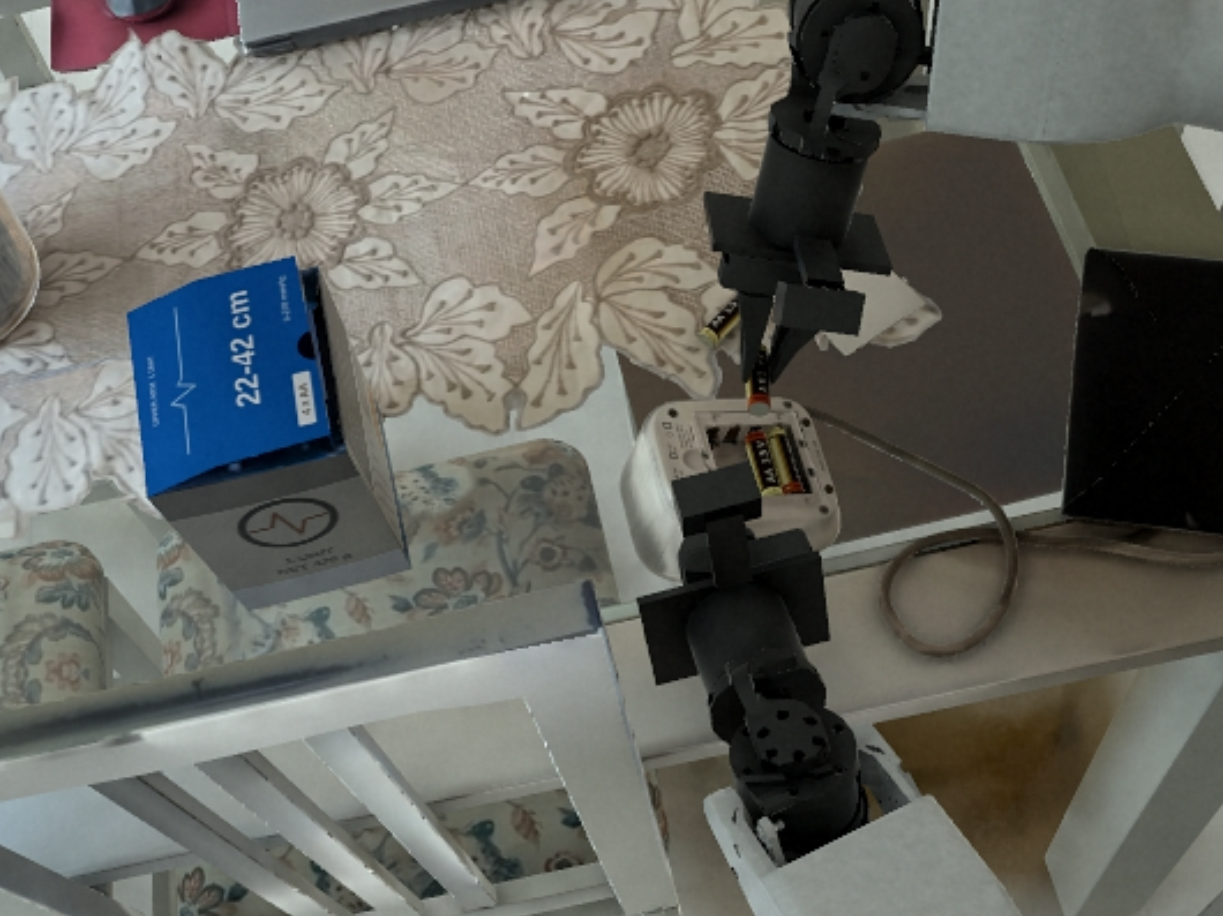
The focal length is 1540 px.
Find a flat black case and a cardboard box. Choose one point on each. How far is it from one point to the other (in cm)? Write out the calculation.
Flat black case: pixel (1175, 344), depth ≈ 100.2 cm
Cardboard box: pixel (282, 425), depth ≈ 86.3 cm
Difference across the image ≈ 56.0 cm
Depth difference = 100.2 - 86.3 = 13.9 cm
Distance = √(difference across the image² + depth difference²) = √(56.0² + 13.9²) = 57.7 cm
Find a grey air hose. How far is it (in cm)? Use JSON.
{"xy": [1159, 554], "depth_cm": 94.6}
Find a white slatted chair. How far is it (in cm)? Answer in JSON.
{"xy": [554, 877], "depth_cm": 113.3}
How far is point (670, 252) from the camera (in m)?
1.11
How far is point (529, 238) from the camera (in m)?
1.13
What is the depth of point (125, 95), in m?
1.26
